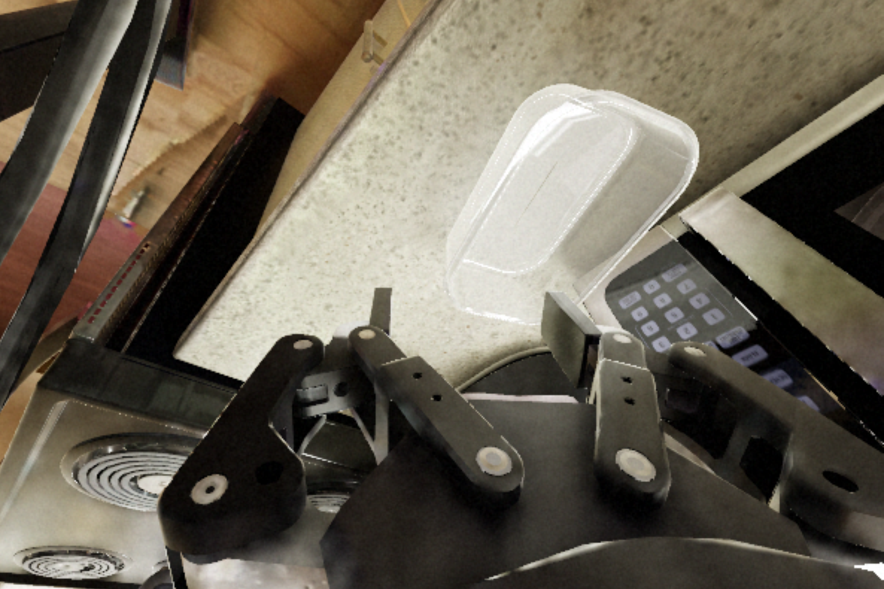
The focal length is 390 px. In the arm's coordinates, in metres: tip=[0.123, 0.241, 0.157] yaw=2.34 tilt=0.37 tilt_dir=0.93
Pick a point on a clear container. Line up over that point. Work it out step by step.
Clear container: at (571, 224)
Where the gripper would land: (425, 145)
Gap right in the image ≈ 0.143 m
Gap up in the image ≈ -0.076 m
Image right, in the arm's axes = (cos(yaw), sin(yaw)) = (cos(2.34), sin(2.34)) = (-0.696, 0.718)
Image up, in the arm's axes = (-sin(yaw), cos(yaw)) = (-0.718, -0.696)
Move = gap right × image right + gap up × image up = 0.143 × (-0.696, 0.718) + (-0.076) × (-0.718, -0.696) = (-0.045, 0.156) m
Target = tip + move = (0.123, 0.241) + (-0.045, 0.156) = (0.078, 0.397) m
Length of the move = √((-0.045)² + 0.156²) = 0.162 m
Lined up to begin with (within 0.02 m)? 0.162 ≥ 0.02, so no
